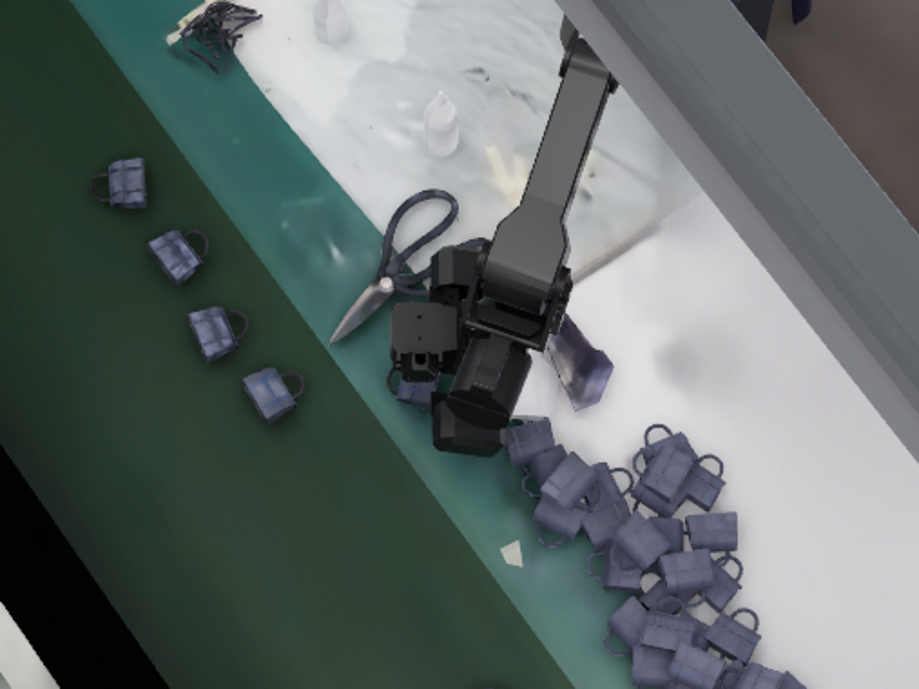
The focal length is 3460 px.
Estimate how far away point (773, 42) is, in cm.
413.4
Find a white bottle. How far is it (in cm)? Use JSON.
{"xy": [443, 113], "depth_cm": 316.1}
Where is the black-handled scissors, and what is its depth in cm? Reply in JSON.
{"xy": [386, 272], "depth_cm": 317.3}
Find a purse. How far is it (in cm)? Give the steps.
Position in the image: (267, 403)
Edge pixels: (264, 368), (288, 409)
Size in the image = √((288 - 264)² + (409 - 368)²) = 48 px
Actual size ≈ 4.5 cm
Depth = focal length · actual size / size in the image = 3460 · 4.5 / 48 = 324.4 cm
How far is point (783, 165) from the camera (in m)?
1.735
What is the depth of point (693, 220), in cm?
321.8
